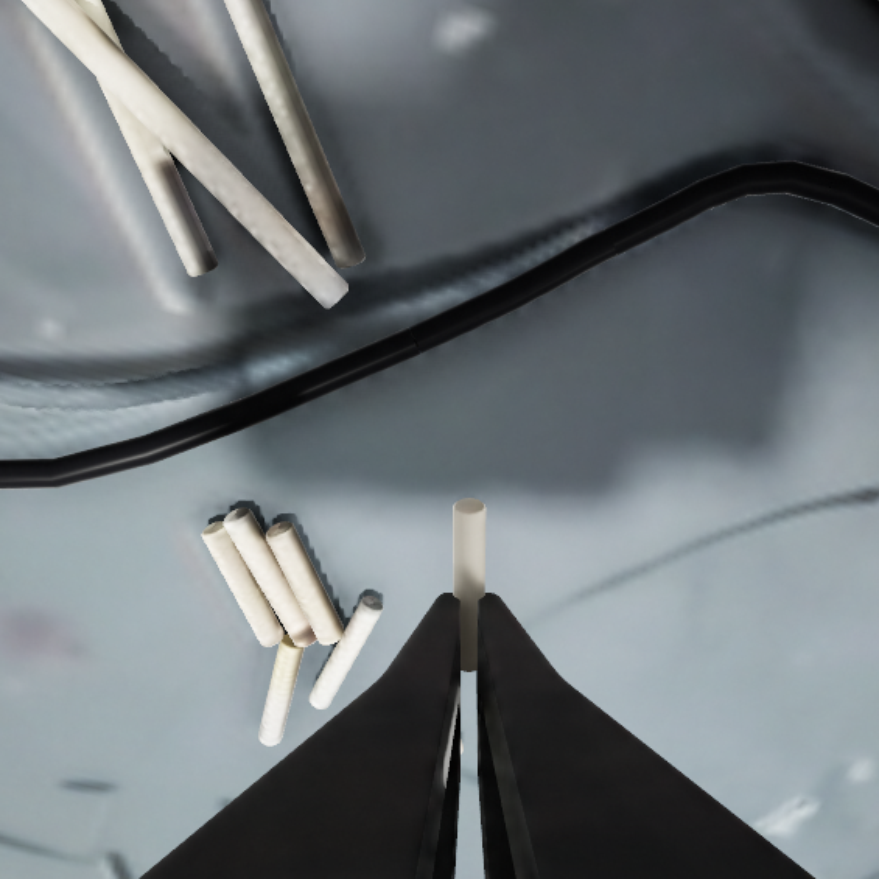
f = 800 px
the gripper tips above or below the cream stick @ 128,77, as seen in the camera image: below
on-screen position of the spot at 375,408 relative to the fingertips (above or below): above
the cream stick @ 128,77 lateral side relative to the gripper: left
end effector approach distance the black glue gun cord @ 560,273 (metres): 0.033
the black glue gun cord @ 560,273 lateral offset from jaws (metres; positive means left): -0.015
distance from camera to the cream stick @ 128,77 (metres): 0.116
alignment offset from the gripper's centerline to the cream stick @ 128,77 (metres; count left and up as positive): [0.050, 0.076]
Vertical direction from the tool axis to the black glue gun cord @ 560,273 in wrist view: up
